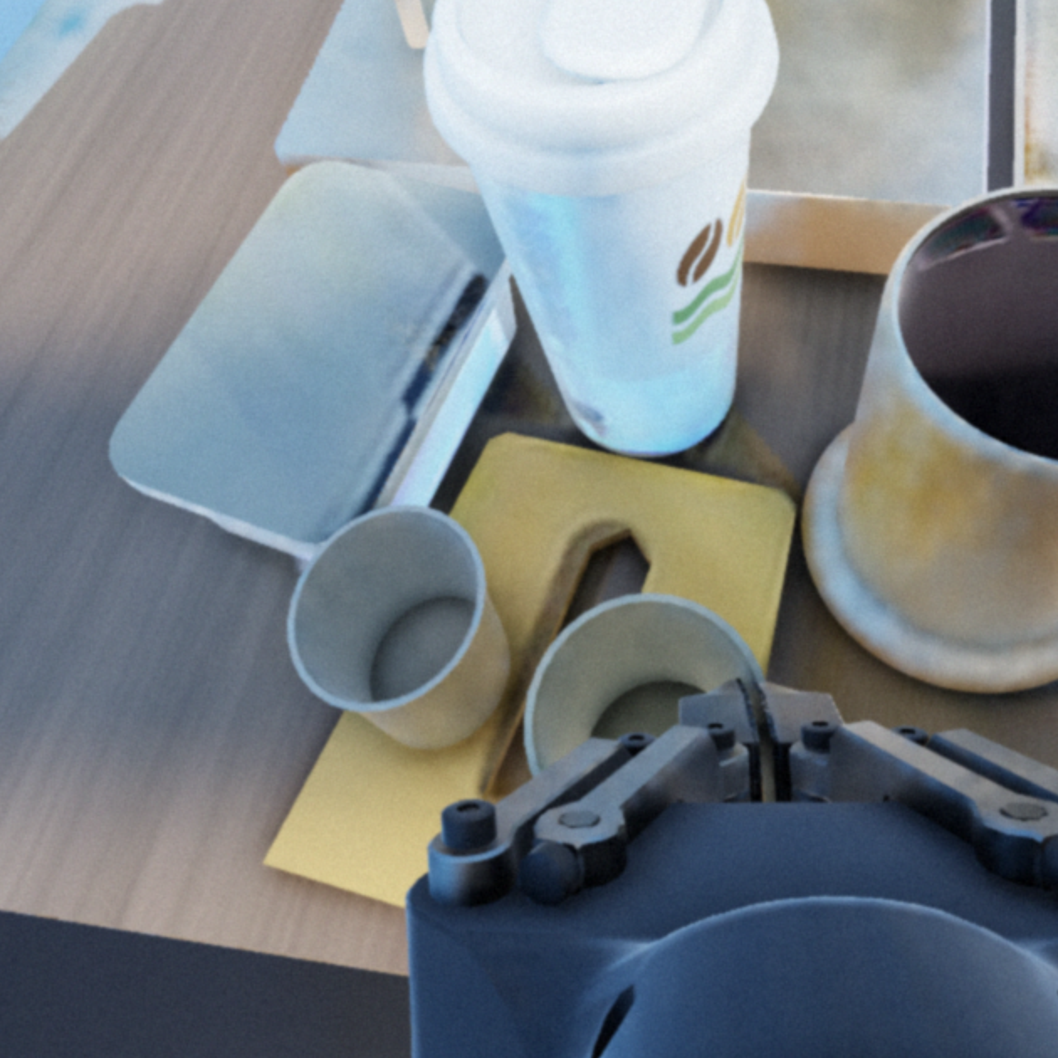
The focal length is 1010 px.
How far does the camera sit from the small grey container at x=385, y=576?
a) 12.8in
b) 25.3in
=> a
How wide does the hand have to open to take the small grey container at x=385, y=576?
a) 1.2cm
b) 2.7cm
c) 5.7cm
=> c
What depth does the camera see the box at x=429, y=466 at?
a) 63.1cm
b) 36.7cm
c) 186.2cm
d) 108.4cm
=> b
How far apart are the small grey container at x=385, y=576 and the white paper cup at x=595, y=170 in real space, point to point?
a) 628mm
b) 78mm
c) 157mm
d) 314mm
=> c
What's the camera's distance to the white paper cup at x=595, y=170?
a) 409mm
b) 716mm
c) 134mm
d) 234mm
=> d
